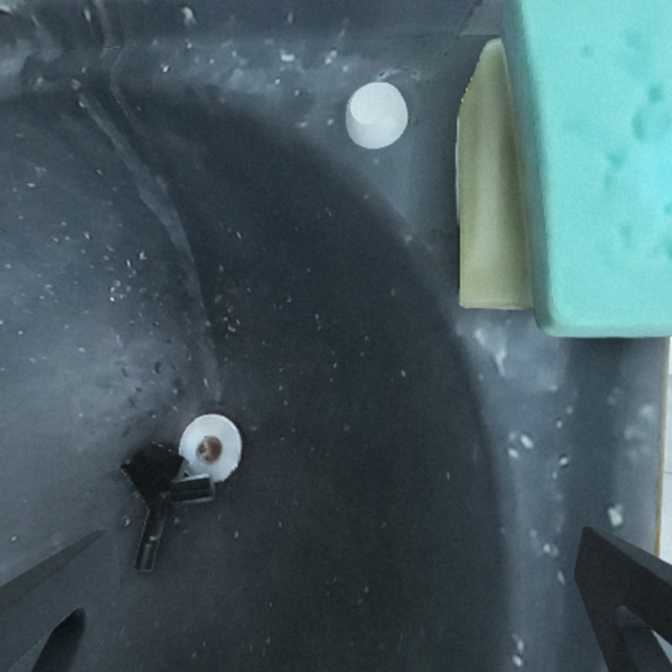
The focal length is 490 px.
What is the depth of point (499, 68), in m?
0.17
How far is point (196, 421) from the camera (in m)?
0.45
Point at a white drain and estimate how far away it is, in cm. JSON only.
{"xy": [205, 445], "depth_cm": 44.3}
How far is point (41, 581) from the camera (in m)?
0.08
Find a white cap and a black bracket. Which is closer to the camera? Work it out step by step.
White cap: pixel (364, 118), depth ≈ 20.0 cm
Black bracket: pixel (172, 490), depth ≈ 40.2 cm
Comparison: 20.0 < 40.2
Closer to the camera: white cap
